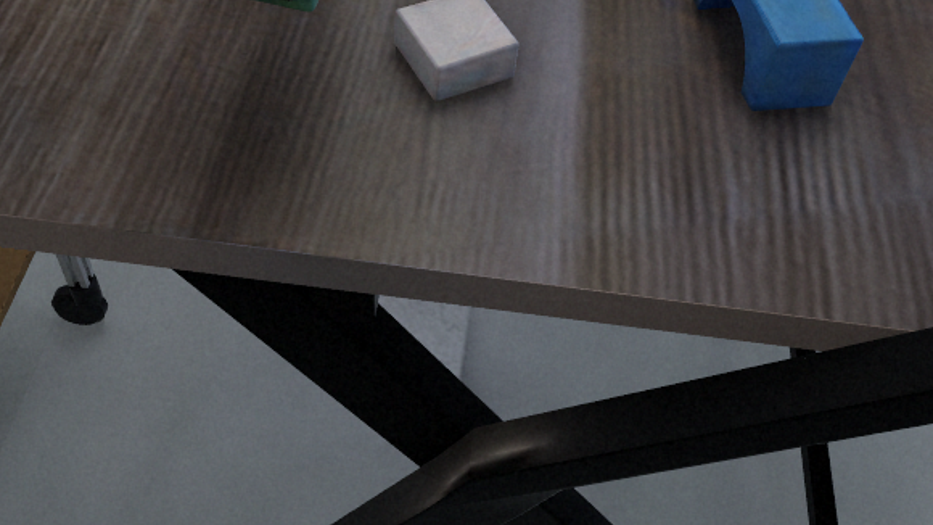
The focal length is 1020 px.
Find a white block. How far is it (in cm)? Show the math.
Location: (443, 49)
Edges: (405, 58), (506, 27)
Size in pixels = √((506 − 405)² + (58 − 27)²) = 106 px
True size ≈ 3.4 cm
Distance from the camera = focal length × true size ÷ size in pixels = 1020 × 3.4 ÷ 106 = 32.7 cm
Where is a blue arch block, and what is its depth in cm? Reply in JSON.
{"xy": [779, 68], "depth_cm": 31.8}
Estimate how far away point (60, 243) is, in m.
0.286
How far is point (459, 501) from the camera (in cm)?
34.9
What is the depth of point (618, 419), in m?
0.318
